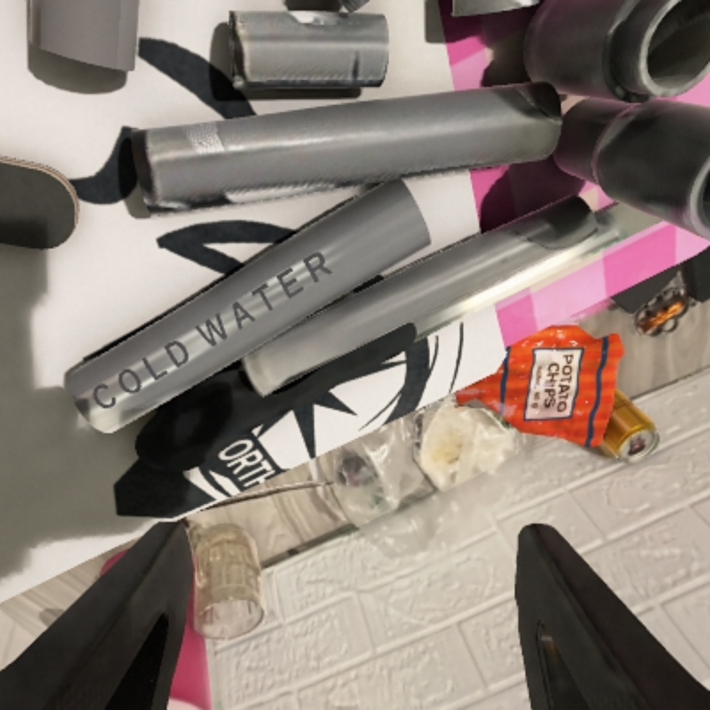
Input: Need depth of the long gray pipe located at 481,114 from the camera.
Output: approximately 183 millimetres
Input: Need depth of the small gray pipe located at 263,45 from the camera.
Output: approximately 162 millimetres
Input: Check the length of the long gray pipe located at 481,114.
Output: approximately 145 millimetres
